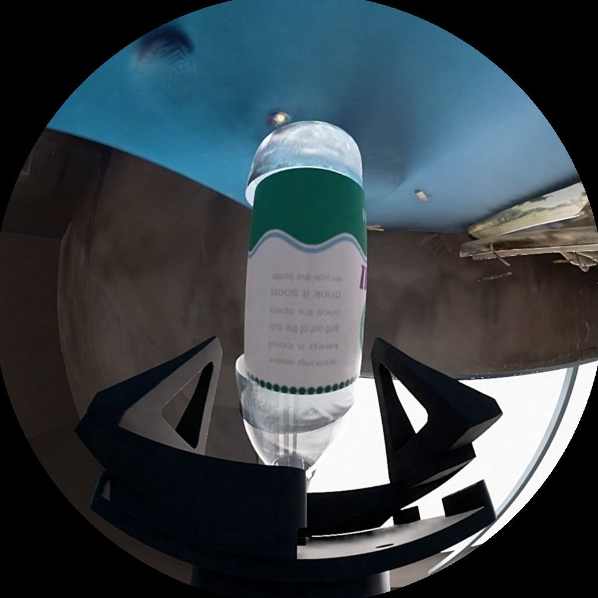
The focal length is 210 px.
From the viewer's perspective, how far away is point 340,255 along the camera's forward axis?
0.077 m

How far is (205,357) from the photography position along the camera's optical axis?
3.74 inches

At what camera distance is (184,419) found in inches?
3.31

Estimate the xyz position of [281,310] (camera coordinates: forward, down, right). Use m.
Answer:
(0.076, 0.004, -0.006)

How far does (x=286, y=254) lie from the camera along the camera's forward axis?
0.076 meters

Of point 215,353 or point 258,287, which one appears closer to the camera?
point 258,287

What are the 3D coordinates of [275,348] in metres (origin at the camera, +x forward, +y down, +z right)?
(0.077, 0.018, -0.009)

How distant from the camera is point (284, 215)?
0.076 metres

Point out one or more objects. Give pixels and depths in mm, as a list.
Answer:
- clear water bottle [308, 226]: 74 mm
- split bamboo cane [496, 222]: 130 mm

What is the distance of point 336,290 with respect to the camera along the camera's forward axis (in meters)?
0.077

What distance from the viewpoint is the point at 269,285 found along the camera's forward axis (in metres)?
0.078

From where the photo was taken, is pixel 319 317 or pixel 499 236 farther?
pixel 499 236

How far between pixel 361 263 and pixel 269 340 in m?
0.049

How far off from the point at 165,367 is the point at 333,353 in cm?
6.7

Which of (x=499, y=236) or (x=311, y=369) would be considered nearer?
(x=311, y=369)

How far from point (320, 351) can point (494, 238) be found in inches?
8.96

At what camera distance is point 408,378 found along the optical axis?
2.85 inches
